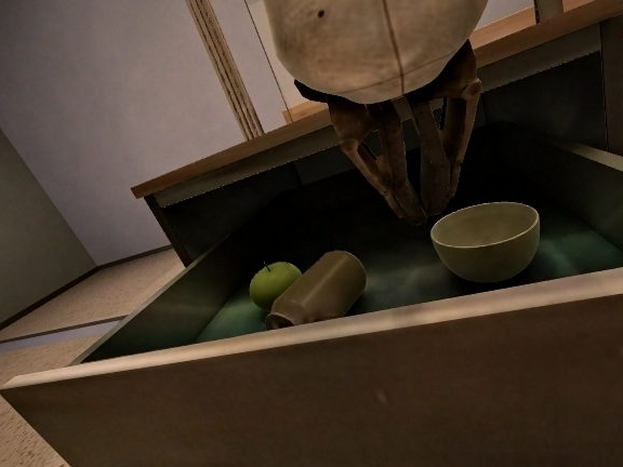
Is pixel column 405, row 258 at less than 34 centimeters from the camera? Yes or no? No.
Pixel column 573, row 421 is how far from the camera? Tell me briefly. Pixel column 573, row 421 is at a depth of 16.2 centimeters.
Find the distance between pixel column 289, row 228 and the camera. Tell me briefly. Pixel column 289, row 228 sits 79.3 centimeters from the camera.
